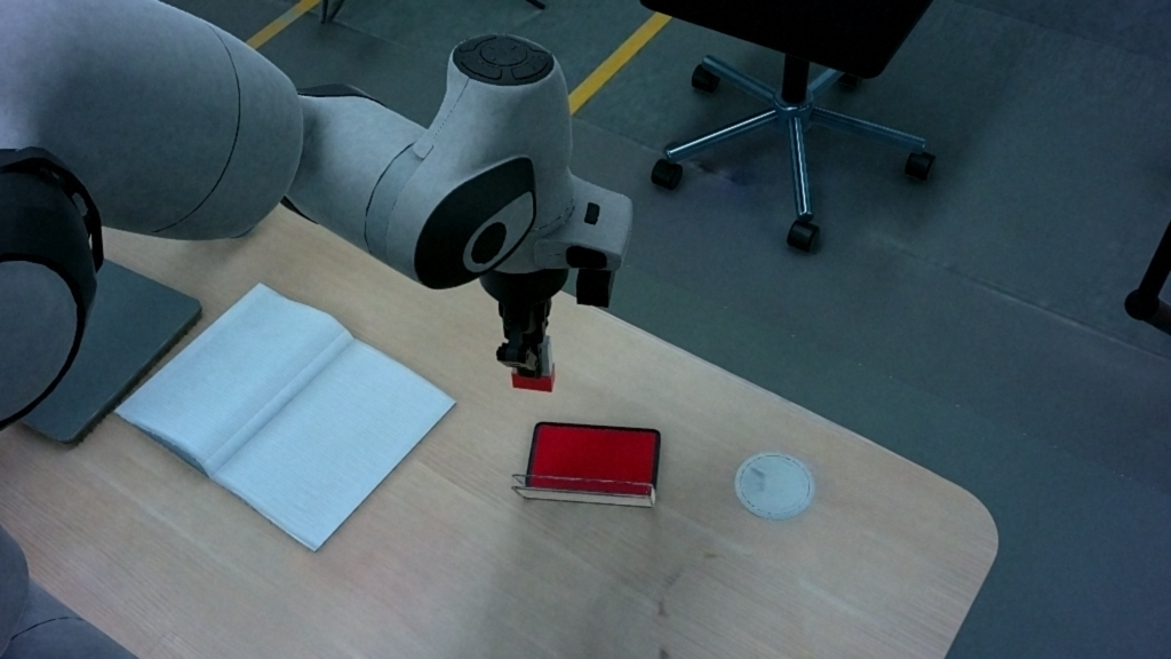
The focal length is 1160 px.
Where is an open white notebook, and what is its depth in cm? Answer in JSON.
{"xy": [323, 427], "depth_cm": 120.1}
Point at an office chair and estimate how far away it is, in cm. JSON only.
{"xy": [833, 44], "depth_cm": 190.7}
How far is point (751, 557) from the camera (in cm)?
108.3
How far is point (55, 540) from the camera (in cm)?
113.7
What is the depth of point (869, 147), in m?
2.44
